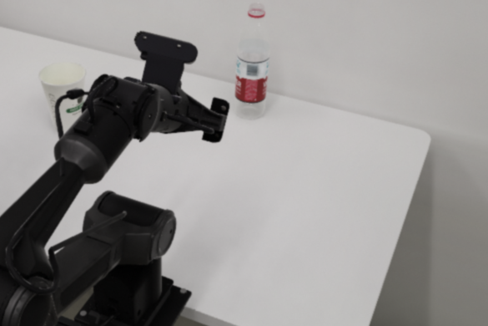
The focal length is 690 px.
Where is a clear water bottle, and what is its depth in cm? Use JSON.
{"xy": [245, 92], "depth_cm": 131.2}
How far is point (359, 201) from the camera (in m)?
1.161
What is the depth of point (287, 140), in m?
1.298
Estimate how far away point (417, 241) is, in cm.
151.3
